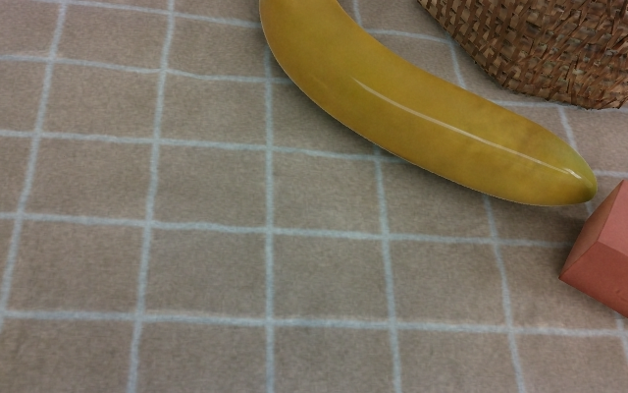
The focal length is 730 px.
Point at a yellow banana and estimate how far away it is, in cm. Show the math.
Pixel: (406, 101)
Edge pixels: (260, 14), (571, 204)
Apparent span = sqrt((571 - 260)**2 + (204 - 14)**2) = 364 px
Actual span ~ 15.8 cm
Distance = focal length * actual span / apparent span = 730 * 15.8 / 364 = 31.7 cm
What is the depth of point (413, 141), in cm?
30.3
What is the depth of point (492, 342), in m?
0.28
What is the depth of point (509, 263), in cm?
30.3
